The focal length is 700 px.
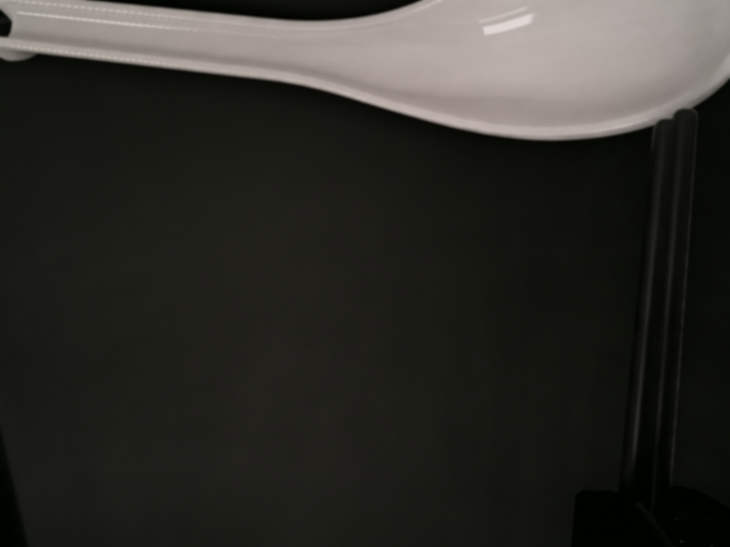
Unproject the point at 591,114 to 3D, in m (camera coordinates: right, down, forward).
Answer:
(0.045, -0.031, 0.139)

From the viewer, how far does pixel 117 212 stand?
17.7 cm

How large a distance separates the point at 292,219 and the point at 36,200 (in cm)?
6.6

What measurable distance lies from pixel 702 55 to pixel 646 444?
7.1cm

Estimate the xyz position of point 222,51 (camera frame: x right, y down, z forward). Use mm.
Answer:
(-32, -50, 158)

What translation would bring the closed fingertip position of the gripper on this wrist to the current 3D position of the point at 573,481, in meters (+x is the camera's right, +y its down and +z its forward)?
(0.007, 0.007, 0.059)

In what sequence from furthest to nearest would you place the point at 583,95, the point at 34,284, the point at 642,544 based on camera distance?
the point at 34,284 → the point at 583,95 → the point at 642,544

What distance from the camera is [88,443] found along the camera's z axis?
0.193 m

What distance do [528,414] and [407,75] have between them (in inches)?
3.45

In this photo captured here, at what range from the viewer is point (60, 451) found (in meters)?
0.195

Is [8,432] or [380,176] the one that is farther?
[8,432]

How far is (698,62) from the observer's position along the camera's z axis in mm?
129

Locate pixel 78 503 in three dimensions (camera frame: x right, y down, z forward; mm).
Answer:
(-80, 65, 198)

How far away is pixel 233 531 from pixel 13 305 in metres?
0.085

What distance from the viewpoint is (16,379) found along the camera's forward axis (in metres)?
0.191

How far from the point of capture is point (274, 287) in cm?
17.7

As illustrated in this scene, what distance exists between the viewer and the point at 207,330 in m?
0.181

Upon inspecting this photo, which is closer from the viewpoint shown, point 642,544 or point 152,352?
point 642,544

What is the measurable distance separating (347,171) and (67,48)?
2.64 inches

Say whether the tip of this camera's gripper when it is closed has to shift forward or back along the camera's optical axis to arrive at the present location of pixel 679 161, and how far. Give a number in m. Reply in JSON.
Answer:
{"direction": "back", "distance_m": 0.018}

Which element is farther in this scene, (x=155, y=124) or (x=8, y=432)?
(x=8, y=432)

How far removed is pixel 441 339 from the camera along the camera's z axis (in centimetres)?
17.5

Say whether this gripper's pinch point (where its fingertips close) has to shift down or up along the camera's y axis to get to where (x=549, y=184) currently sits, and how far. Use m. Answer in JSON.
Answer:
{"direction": "up", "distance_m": 0.066}

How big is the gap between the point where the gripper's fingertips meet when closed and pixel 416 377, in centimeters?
6.9

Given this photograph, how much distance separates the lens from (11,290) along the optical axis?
0.185m

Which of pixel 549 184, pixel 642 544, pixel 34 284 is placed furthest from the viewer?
pixel 34 284

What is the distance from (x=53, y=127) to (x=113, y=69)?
2.2 cm
